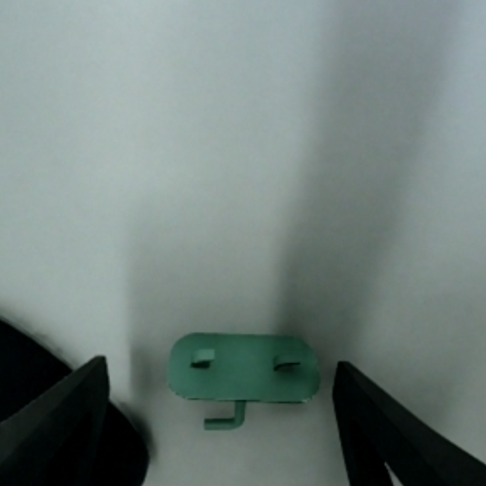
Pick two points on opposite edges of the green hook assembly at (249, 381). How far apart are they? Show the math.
Real size ≈ 4.6 cm
Edges: (167, 381), (320, 381)
Apparent size = 320 - 167 = 153 px
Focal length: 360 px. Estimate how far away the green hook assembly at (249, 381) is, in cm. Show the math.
Distance = focal length · real size / apparent size = 360 · 4.6 / 153 = 10.8 cm
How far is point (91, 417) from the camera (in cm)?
9.3
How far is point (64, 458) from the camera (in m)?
0.088
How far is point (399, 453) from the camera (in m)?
0.068
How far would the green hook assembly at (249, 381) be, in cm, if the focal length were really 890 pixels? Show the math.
Distance = focal length · real size / apparent size = 890 · 4.6 / 153 = 26.8 cm
